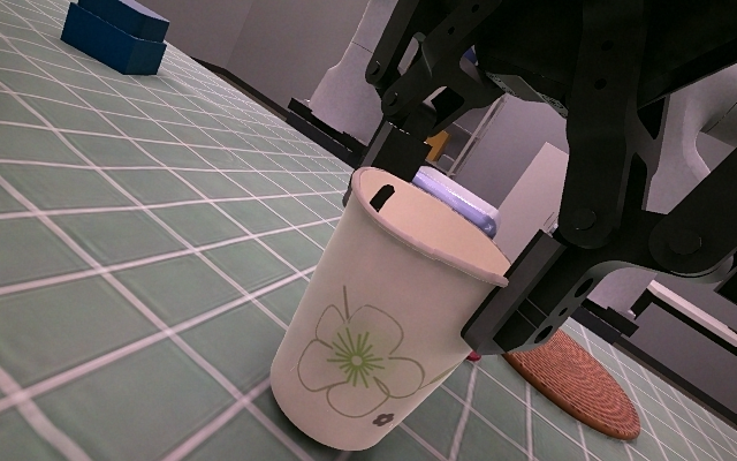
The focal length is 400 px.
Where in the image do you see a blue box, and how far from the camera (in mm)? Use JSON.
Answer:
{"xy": [91, 24], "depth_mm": 373}

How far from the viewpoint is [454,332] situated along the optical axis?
0.369 feet

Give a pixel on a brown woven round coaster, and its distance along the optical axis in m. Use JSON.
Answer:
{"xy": [571, 391], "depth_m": 0.283}

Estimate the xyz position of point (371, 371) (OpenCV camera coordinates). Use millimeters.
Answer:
(1, 42, 121)

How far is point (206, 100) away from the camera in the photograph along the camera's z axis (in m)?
0.463

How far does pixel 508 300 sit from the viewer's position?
10.3cm

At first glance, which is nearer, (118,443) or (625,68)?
(625,68)

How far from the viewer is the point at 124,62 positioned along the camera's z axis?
38.4 centimetres

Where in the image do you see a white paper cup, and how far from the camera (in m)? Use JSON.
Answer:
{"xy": [419, 251], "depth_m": 0.106}

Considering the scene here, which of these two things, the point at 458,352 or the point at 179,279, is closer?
the point at 458,352

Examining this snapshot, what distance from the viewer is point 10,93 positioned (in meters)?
0.235

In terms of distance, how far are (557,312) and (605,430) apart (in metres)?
0.224

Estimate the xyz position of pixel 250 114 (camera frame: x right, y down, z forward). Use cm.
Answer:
(-15.4, -15.1, 52.6)

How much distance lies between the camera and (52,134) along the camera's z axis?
225 millimetres

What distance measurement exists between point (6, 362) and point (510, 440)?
0.683ft

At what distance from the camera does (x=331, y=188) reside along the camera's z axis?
16.87 inches

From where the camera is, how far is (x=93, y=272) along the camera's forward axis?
6.14 inches

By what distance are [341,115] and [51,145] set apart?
52.6 cm

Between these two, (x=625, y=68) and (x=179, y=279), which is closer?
(x=625, y=68)

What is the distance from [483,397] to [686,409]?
0.342 m
